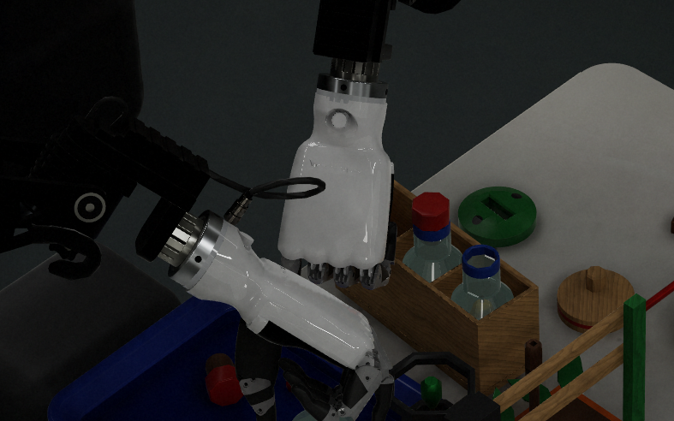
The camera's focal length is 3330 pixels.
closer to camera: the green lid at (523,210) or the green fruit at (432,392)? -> The green fruit
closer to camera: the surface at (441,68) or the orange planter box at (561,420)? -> The orange planter box at (561,420)
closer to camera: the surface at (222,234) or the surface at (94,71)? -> The surface at (222,234)
